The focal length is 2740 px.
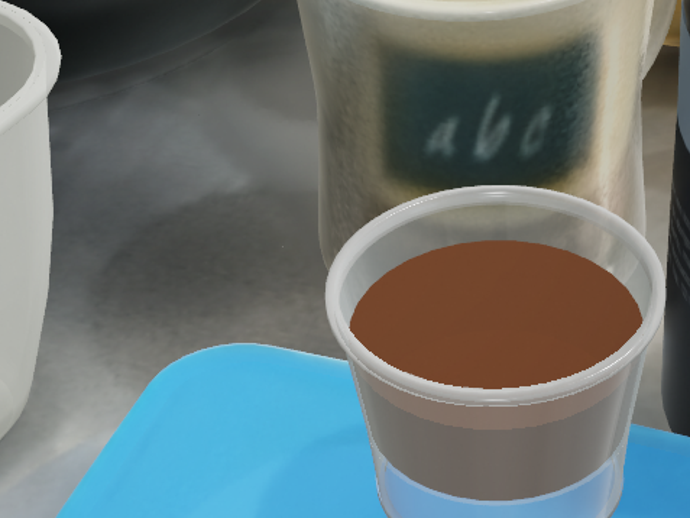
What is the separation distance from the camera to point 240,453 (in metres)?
0.565

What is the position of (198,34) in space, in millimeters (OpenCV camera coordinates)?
(-40, -61, 742)

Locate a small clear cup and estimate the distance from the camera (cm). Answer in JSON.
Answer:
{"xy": [509, 411], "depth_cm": 50.3}

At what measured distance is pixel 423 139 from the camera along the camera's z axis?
1.993 feet

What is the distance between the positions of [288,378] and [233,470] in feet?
0.100

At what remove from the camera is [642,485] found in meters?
0.551

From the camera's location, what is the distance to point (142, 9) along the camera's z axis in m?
0.722

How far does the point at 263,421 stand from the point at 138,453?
2.7cm

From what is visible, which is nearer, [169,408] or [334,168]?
[169,408]

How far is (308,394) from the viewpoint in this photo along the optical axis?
579 millimetres

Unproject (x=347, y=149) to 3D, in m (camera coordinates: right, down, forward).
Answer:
(0.001, -0.025, 0.626)

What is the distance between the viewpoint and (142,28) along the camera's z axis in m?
0.725

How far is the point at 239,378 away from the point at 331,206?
75 mm

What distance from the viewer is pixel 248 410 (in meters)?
0.576

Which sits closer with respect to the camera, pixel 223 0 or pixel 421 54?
pixel 421 54

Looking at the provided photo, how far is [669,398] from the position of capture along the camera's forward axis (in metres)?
0.599

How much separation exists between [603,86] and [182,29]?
0.534ft

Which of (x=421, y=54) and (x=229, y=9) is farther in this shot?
(x=229, y=9)
